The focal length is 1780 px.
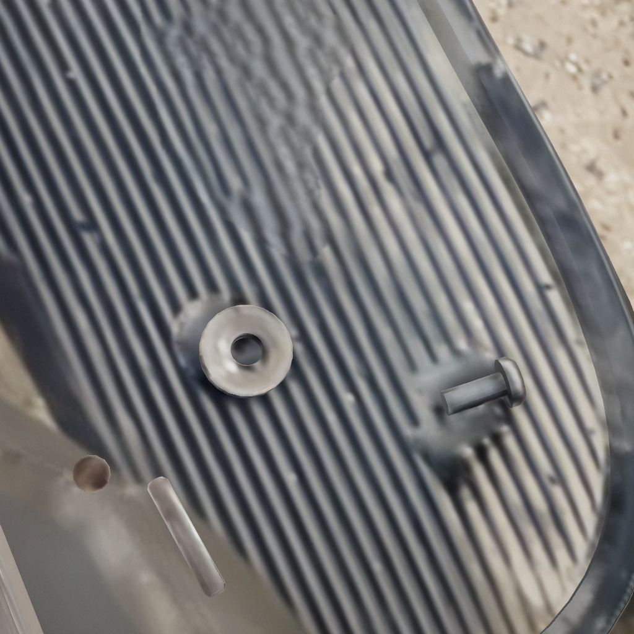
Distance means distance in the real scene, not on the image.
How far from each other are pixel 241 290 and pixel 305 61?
0.06 meters

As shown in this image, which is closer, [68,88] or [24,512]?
[24,512]

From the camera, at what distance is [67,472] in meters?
0.40

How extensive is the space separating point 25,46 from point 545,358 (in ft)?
0.48

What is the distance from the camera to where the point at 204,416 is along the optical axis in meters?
0.41

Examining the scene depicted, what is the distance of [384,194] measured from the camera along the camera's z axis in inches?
16.85

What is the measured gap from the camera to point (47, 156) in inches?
16.75

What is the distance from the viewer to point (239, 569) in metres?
0.40

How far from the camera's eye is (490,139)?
17.08 inches

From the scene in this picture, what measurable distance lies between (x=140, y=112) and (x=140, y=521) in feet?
0.33

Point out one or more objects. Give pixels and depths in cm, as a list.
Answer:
- grey bolt (494, 384): 40.8 cm
- metal washer (282, 353): 40.9 cm

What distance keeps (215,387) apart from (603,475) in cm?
9.2

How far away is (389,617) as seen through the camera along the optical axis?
0.40m

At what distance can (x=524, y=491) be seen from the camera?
1.343 ft

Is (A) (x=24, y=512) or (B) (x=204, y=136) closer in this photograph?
(A) (x=24, y=512)

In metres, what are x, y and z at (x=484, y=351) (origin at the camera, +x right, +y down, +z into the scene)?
(0.039, 0.008, 0.418)

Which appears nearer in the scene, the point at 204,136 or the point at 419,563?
the point at 419,563

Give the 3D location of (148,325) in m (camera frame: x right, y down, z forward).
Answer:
(-0.039, 0.002, 0.415)
